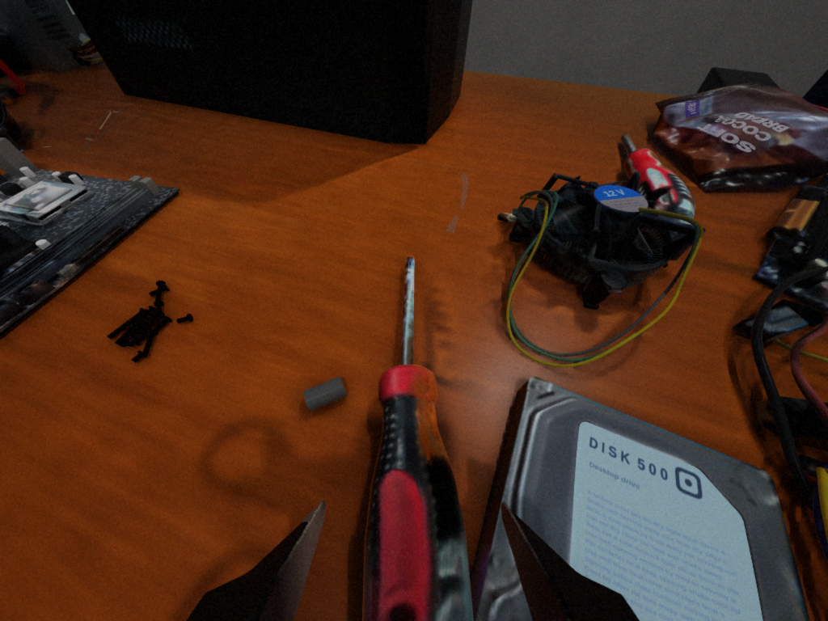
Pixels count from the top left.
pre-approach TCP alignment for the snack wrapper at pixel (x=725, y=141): Right 29.9 cm and up 20.5 cm.
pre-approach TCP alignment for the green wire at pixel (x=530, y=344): Right 7.0 cm and up 3.1 cm.
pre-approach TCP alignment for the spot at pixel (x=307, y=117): Left 12.3 cm and up 26.1 cm.
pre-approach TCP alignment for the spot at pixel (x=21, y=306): Left 25.3 cm and up 5.3 cm.
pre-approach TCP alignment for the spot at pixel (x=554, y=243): Right 9.2 cm and up 9.3 cm.
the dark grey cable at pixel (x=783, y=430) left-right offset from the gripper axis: Right 17.5 cm.
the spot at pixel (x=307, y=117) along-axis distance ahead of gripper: 28.7 cm.
